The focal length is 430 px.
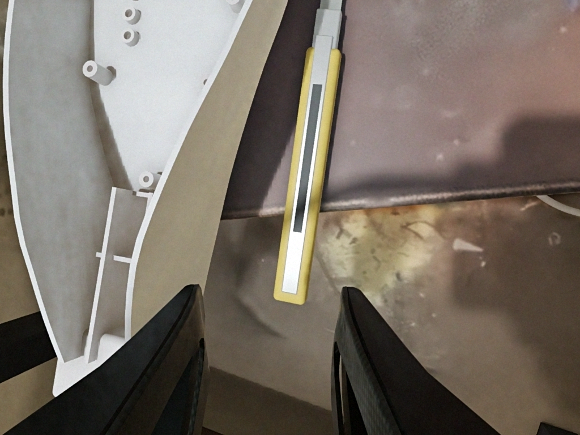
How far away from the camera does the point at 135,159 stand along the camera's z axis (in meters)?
0.17

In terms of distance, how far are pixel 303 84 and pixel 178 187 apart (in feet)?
0.22

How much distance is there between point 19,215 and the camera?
13.0 cm

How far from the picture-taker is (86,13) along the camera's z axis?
0.549 ft

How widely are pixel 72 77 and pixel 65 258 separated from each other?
6.8cm

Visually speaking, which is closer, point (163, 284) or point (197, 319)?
point (197, 319)

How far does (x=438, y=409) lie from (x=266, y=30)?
11.9 cm

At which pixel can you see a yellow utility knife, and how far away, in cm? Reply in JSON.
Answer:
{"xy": [312, 124], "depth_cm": 16.1}

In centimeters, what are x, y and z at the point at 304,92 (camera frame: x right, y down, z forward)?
(0.5, -4.7, 16.2)

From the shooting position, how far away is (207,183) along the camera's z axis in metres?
0.14

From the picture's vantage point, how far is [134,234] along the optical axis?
0.17 meters

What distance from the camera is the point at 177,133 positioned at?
161mm

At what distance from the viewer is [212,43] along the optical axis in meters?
0.16

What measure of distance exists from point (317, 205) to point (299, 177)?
13 millimetres

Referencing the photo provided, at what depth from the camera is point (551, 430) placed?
1.739 feet

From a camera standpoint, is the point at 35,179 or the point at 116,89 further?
the point at 116,89

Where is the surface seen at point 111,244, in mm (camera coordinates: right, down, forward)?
(-63, 10, 153)

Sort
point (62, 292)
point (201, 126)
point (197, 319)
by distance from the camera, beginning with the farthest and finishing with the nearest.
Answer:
point (62, 292) → point (201, 126) → point (197, 319)
